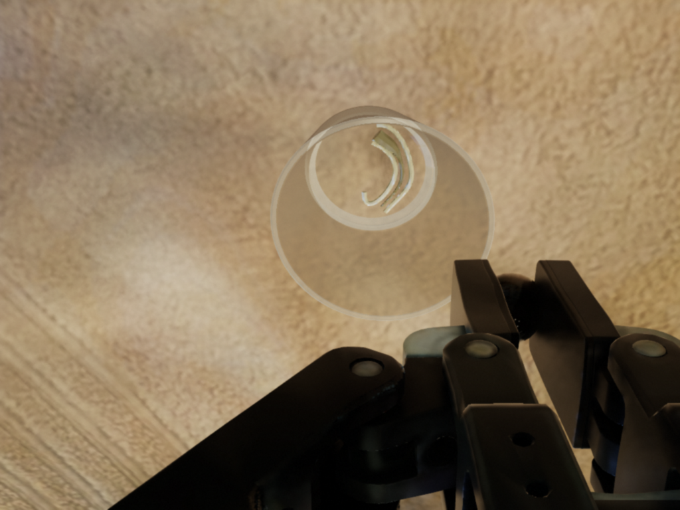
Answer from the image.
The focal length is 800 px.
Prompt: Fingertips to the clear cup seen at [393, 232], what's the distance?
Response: 67 millimetres

